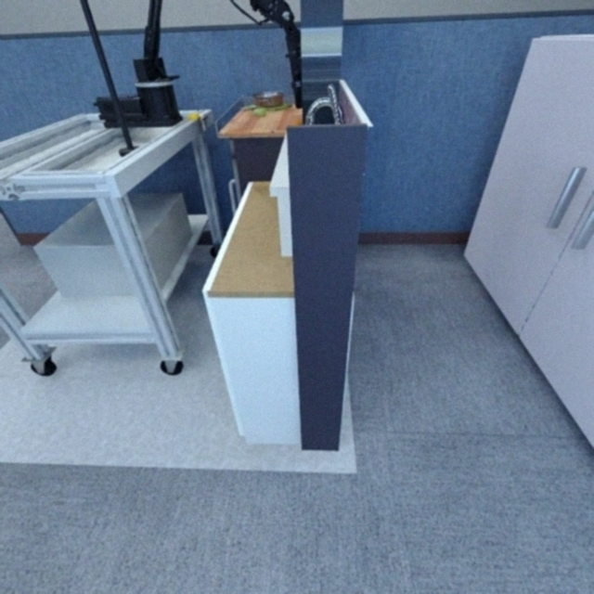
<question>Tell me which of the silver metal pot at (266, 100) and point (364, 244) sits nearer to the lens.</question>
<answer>The silver metal pot at (266, 100) and point (364, 244) differ in depth, and the closer of them is the silver metal pot at (266, 100).</answer>
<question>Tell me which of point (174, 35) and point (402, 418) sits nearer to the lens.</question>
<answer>Point (174, 35) and point (402, 418) differ in depth, and the closer of them is point (402, 418).</answer>
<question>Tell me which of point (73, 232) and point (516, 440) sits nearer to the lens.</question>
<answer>Point (73, 232) and point (516, 440) differ in depth, and the closer of them is point (516, 440).</answer>
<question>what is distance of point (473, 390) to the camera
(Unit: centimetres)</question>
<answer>From the lens, point (473, 390) is about 86.7 cm away.</answer>
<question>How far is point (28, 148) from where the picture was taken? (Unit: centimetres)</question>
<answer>The estimated depth of point (28, 148) from the camera is 86.6 cm.</answer>
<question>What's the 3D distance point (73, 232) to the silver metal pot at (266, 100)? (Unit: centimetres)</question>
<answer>In the real scene, point (73, 232) and the silver metal pot at (266, 100) are separated by 65.5 cm, point to point.</answer>
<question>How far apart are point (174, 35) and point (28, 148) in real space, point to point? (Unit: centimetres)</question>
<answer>Between point (174, 35) and point (28, 148), the distance is 58.1 cm.</answer>
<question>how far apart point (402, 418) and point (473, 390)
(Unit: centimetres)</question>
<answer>In the real scene, point (402, 418) and point (473, 390) are separated by 21.8 cm, point to point.</answer>
